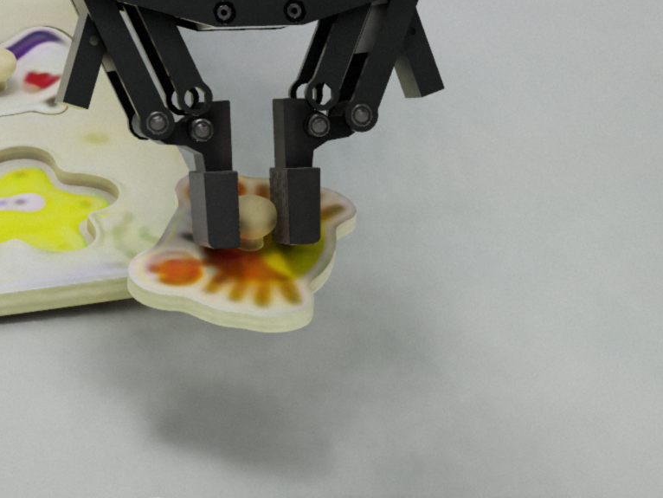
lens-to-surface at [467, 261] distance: 64 centimetres.
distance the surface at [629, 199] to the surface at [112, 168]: 14 centimetres.
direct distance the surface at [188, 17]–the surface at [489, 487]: 13 centimetres.
